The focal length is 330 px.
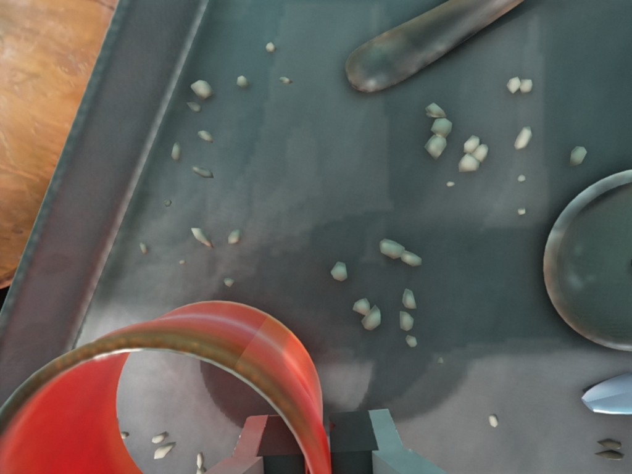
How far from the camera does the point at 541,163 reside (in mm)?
119

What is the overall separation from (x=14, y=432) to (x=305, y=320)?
8.1 cm

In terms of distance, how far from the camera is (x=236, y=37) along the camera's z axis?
11.9 centimetres

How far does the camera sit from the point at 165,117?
12.0 centimetres

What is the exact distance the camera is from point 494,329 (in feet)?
0.402

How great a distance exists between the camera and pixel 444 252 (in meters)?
0.121

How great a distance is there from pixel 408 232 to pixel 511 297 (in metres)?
0.046

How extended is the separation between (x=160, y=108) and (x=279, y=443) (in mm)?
115

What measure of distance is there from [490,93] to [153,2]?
0.118m

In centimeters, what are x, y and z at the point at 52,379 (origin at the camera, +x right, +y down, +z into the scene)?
(-4.9, 2.7, 6.1)

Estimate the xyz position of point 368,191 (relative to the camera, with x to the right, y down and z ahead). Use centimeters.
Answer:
(1.9, -1.7, 12.1)

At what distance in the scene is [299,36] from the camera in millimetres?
118

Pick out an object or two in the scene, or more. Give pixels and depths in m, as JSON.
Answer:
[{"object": "red round dough cutter", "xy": [41, 437], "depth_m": 0.074}, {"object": "dough scrap", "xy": [392, 252], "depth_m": 0.118}]

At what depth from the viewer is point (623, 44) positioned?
0.117 m

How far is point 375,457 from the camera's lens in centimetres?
6.2
